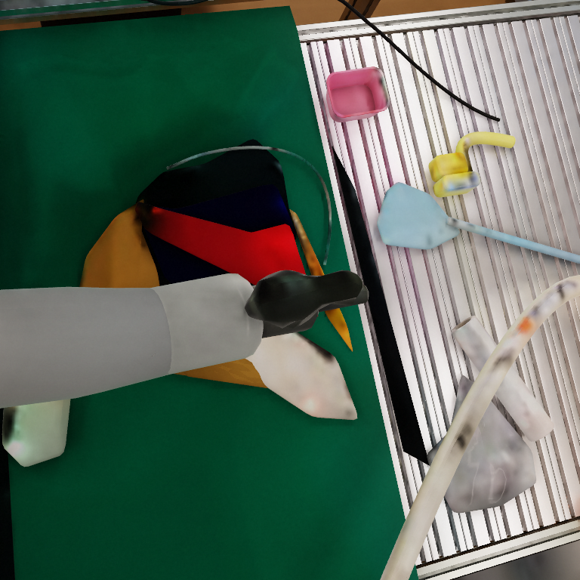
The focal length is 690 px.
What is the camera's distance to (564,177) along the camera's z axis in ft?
4.077

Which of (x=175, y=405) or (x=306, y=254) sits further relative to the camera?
(x=306, y=254)

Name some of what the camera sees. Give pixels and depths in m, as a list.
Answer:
- white tube (525, 406): 1.092 m
- light blue utensil (408, 229): 1.127 m
- pink basket (351, 101): 1.165 m

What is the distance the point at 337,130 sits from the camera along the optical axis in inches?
45.50

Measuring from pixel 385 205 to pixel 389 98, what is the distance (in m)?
0.178

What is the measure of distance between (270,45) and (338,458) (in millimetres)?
684

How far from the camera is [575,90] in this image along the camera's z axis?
1.269m

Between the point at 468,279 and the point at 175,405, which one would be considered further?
the point at 468,279

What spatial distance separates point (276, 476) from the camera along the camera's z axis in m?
1.036

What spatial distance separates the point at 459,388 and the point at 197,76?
0.661 meters

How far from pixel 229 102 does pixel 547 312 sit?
0.605m

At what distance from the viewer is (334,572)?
1031 millimetres

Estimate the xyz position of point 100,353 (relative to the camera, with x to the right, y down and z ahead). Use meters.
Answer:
(-0.144, 0.048, 0.524)

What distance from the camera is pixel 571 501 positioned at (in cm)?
113.3

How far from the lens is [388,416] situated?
109.1cm

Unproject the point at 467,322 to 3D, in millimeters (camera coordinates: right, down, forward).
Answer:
(291, 54, 1130)

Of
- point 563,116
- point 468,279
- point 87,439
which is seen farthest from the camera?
point 563,116

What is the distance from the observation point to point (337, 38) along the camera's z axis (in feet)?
3.914
